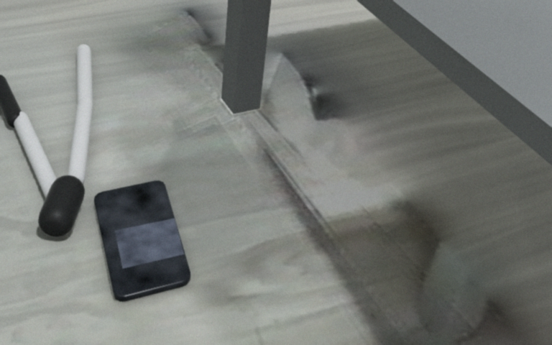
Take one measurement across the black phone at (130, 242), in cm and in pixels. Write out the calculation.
Physical size ≈ 8.2 cm
Endpoints: (103, 248), (178, 232)
Size in the image = √((178 - 103)² + (248 - 232)²) = 77 px
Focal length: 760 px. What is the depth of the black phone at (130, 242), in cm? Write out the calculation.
Distance from the camera = focal length × physical size / size in the image = 760 × 8.2 / 77 = 80.9 cm
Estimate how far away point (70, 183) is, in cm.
83.0
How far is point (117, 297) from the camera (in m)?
0.753
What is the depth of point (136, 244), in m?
0.808
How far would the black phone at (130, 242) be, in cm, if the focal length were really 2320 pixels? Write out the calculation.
Distance from the camera = focal length × physical size / size in the image = 2320 × 8.2 / 77 = 247.1 cm
